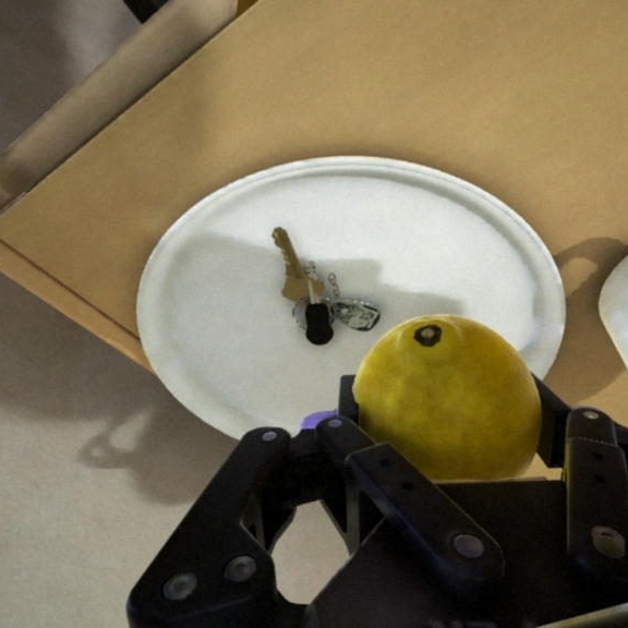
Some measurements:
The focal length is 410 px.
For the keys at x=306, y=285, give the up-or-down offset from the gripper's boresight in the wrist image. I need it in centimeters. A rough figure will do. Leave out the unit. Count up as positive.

3

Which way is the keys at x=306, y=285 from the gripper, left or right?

left

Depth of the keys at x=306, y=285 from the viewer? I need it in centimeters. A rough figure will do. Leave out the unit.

24

